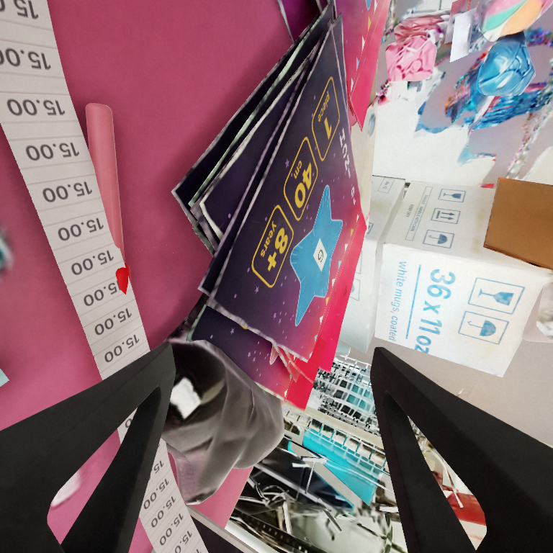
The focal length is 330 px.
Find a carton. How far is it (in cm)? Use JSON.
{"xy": [453, 287], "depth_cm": 69.7}
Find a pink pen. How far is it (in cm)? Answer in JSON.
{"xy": [106, 174], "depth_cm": 11.1}
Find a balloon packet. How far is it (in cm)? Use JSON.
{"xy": [216, 205], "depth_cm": 14.0}
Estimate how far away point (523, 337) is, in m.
0.670
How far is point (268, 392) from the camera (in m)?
0.286
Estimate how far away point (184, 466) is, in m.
0.190
